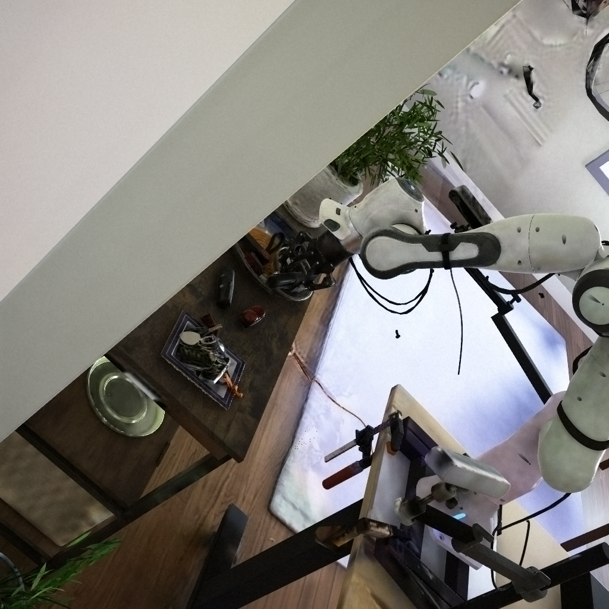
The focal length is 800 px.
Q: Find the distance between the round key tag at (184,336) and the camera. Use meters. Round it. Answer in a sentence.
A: That's 1.5 m.
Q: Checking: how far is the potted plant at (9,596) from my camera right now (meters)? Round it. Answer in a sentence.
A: The depth is 1.6 m.
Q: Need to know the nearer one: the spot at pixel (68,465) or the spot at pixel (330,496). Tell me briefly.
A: Should be the spot at pixel (68,465).
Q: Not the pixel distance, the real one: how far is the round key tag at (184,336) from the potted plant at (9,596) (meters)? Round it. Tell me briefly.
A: ~0.6 m
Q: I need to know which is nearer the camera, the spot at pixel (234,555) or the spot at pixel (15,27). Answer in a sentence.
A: The closer one is the spot at pixel (15,27).
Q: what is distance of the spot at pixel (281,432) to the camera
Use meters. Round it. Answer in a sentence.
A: I'd say 2.8 m.
